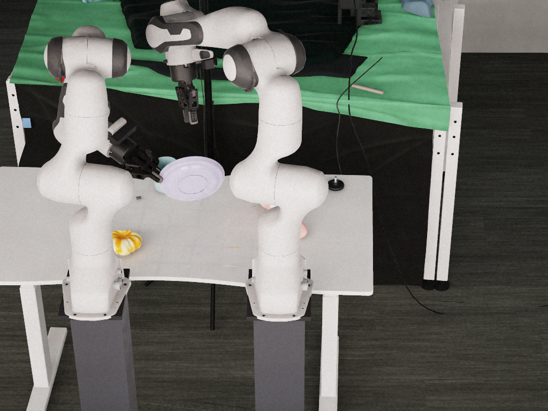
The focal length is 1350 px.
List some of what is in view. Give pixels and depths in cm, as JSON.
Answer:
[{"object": "purple plate", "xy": [207, 176], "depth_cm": 386.5}]

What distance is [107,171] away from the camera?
11.286 feet

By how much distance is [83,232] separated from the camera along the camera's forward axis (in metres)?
3.514

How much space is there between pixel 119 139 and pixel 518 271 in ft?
6.131

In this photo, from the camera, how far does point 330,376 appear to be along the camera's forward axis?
438.9 centimetres

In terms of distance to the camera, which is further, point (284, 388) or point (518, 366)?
point (518, 366)

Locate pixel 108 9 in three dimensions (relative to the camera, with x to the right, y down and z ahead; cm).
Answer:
(-61.9, -73.5, 504.5)

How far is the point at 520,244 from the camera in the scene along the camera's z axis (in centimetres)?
515.9

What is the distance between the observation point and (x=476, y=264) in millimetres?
5062

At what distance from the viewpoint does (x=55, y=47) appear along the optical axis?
3409 millimetres

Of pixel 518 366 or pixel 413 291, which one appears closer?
pixel 518 366

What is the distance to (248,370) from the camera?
459.8 cm

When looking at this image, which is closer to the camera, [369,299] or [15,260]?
[15,260]

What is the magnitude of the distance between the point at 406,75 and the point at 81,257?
152.4cm

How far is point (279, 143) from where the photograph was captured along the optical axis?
3364 mm

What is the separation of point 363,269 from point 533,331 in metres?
1.086

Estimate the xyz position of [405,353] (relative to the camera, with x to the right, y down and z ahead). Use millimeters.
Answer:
(455, 512, 4661)

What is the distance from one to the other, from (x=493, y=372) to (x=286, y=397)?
1.039 metres
